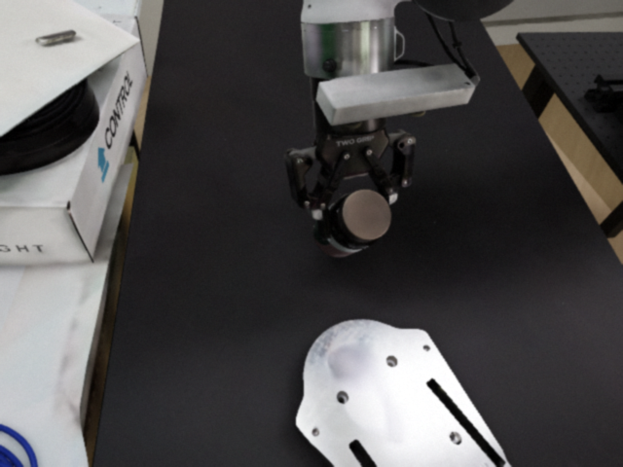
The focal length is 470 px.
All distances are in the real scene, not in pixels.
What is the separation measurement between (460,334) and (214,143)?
463mm

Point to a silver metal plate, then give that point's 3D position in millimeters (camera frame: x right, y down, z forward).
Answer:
(369, 393), at (63, 174, 514)

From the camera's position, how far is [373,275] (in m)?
0.63

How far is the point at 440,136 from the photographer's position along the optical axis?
0.81 meters

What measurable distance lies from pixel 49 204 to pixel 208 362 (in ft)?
0.84

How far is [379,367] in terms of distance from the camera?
53.3 centimetres

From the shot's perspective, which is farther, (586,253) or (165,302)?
(586,253)

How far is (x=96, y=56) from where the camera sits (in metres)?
0.62

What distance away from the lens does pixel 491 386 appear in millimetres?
556

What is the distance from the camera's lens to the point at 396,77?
0.40 meters

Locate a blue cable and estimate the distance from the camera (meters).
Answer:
(13, 433), 0.495 meters

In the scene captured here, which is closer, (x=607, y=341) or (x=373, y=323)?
(x=373, y=323)

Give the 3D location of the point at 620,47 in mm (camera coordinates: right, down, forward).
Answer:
(668, -403, 1023)

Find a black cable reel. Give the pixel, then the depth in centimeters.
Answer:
(31,141), 53.3 centimeters

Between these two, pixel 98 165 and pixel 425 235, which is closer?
pixel 98 165

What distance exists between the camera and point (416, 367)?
537 millimetres

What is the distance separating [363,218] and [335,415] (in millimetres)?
210

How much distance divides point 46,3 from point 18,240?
0.33m

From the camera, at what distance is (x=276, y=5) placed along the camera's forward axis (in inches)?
40.20

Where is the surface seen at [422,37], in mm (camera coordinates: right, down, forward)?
(236, -415, 1000)
